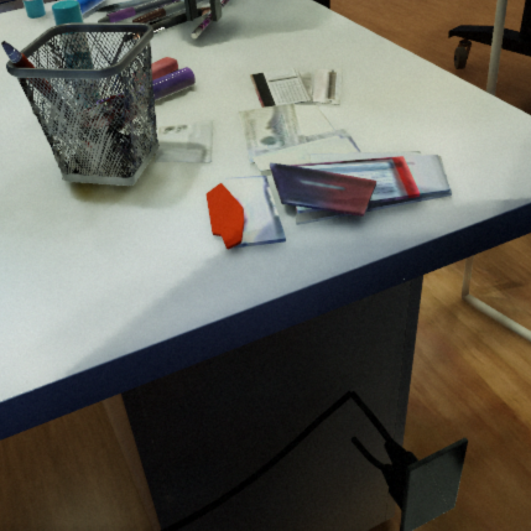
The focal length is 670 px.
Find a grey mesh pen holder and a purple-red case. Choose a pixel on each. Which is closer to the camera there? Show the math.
Grey mesh pen holder: pixel (138, 165), depth: about 57.3 cm
Purple-red case: pixel (347, 197), depth: about 51.1 cm
Compare the depths: 51.1 < 57.3
Closer: purple-red case
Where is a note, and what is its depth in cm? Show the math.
Position in the image: (269, 133)
Edges: (244, 137), (301, 125)
Span in pixels = sqrt((301 - 244)^2 + (137 - 125)^2) = 58 px
Actual span: about 5.6 cm
Depth = focal length * actual span / span in pixels = 670 * 5.6 / 58 = 64.7 cm
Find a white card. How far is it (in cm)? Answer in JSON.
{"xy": [251, 197], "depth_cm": 53.8}
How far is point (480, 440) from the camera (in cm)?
120.1
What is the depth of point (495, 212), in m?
0.502
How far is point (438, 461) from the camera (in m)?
0.673
